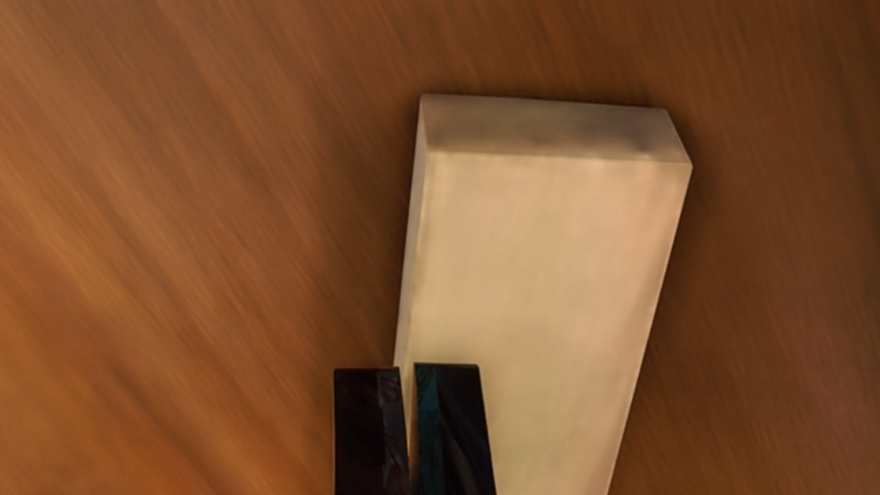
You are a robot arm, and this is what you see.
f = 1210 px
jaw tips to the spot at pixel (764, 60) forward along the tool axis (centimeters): 3.0
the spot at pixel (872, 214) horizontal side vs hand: right
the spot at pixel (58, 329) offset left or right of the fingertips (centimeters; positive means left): +4.6
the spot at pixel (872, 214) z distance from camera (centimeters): 15.4
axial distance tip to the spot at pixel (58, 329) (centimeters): 3.0
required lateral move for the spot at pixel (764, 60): right
